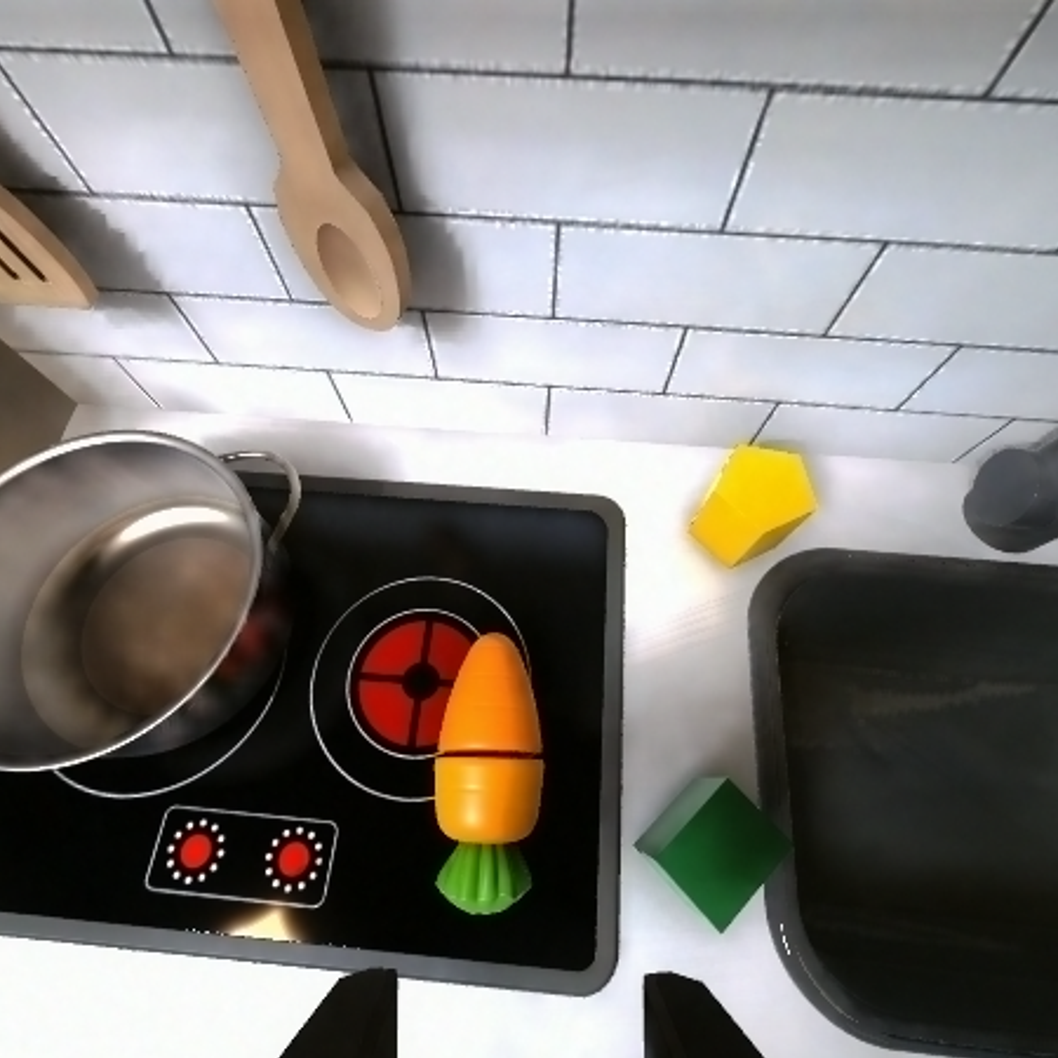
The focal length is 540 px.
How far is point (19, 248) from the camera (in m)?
0.166
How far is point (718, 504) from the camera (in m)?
0.216
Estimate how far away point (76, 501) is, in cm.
22.4
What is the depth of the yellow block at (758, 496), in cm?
21.5
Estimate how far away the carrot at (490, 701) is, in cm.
19.5
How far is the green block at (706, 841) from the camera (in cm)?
17.7
